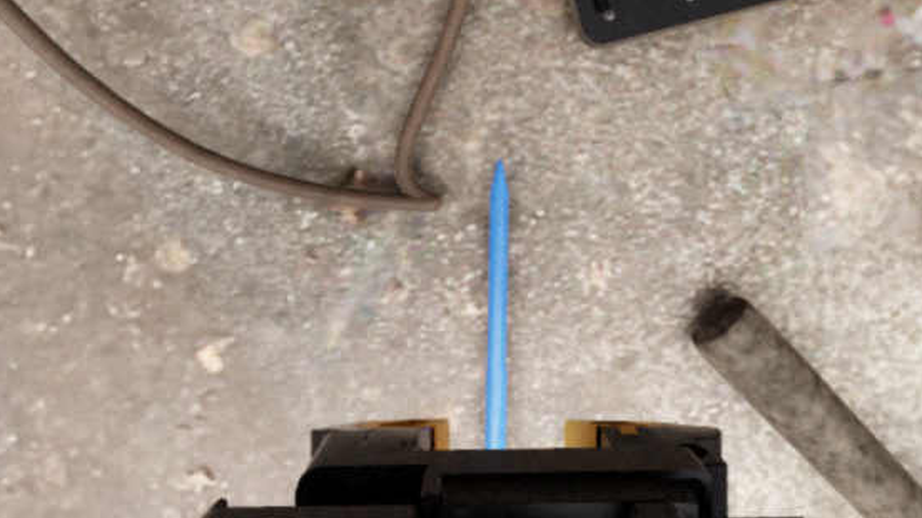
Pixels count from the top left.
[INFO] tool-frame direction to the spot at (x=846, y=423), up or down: Down
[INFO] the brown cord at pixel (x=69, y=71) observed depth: 20 cm
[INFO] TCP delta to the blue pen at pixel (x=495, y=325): Left by 0 cm; up by 3 cm; forward by 6 cm
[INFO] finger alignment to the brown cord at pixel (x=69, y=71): Left by 16 cm; up by 13 cm
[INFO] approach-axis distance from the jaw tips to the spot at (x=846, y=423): 4 cm
